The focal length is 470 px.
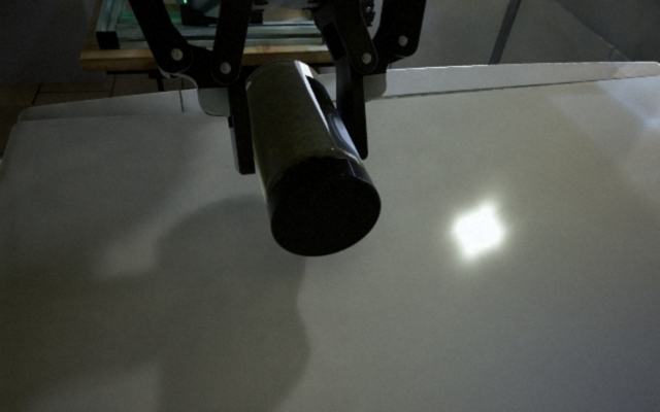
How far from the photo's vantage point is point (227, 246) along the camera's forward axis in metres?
0.230

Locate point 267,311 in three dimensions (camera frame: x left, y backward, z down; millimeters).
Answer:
(27, -206, 46)

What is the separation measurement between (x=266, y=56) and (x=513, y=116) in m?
0.779

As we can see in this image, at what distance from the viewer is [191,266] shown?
219 millimetres

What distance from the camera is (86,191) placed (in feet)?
0.810

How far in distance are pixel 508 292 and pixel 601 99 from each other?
232 millimetres

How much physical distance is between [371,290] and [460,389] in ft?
0.185

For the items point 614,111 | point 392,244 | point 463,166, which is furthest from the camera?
point 614,111

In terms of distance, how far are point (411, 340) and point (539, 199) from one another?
132 millimetres

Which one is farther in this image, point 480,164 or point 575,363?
point 480,164

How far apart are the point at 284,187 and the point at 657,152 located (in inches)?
11.25

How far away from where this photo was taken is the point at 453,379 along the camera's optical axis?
7.53 inches

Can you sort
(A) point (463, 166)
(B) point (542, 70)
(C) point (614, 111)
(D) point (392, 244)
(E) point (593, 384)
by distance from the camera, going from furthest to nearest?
(B) point (542, 70) → (C) point (614, 111) → (A) point (463, 166) → (D) point (392, 244) → (E) point (593, 384)

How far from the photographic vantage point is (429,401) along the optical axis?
7.23 inches

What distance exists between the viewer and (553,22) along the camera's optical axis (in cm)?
165.9

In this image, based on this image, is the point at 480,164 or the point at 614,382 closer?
the point at 614,382

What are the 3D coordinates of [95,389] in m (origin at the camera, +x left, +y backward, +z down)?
(0.087, -0.175, 0.068)

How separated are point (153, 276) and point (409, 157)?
167mm

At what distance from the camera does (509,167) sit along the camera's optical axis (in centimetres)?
29.8

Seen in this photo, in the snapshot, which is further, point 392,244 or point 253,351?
point 392,244

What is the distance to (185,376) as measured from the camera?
18.2 cm

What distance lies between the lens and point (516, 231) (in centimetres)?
25.7

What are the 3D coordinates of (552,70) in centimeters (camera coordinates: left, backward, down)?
(-18.9, -40.1, -11.5)
